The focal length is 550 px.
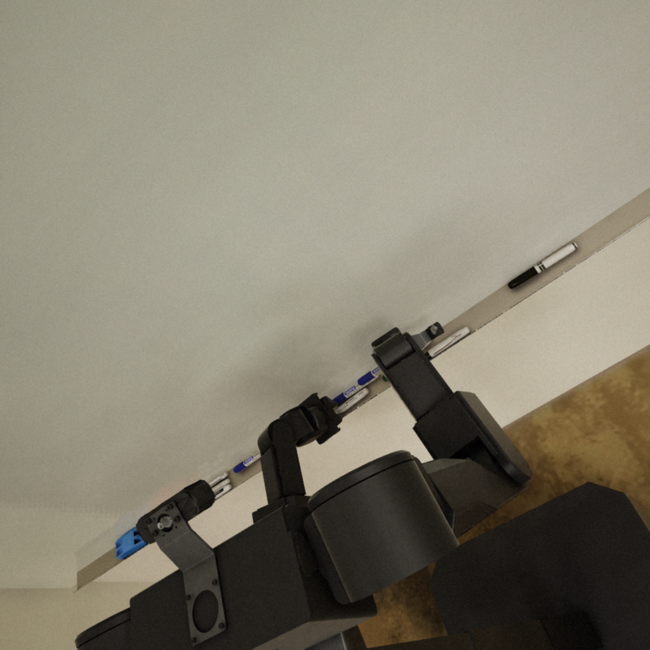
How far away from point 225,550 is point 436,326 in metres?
0.635

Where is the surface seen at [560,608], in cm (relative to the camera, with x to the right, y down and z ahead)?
(59.6, 71.6, 138.3)

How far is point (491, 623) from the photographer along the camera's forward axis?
1.468m

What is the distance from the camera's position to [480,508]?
669 millimetres

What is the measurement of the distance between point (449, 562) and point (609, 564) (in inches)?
16.75

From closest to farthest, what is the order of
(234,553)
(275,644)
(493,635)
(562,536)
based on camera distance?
(275,644)
(234,553)
(493,635)
(562,536)

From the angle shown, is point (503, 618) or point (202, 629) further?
point (503, 618)

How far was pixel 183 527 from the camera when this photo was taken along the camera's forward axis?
1.943 ft

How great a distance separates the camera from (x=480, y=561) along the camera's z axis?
1.540 m

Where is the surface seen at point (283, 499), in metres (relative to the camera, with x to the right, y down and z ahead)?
(-0.077, 0.324, 1.019)

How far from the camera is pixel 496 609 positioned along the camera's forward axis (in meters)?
1.473

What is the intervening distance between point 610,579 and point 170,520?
121.2 cm

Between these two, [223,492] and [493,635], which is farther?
[223,492]

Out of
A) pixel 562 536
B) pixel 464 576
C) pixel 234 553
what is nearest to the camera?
pixel 234 553

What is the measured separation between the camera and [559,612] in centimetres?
138.2

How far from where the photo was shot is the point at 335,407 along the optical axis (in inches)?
52.98

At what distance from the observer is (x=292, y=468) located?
1070mm

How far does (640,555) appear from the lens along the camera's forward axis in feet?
4.334

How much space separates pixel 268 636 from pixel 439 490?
230mm

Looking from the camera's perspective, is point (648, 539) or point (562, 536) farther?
point (562, 536)

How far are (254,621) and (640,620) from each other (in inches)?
45.89

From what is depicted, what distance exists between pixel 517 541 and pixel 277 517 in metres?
1.166

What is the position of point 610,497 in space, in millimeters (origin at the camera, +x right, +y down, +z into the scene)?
(730, 443, 1401)
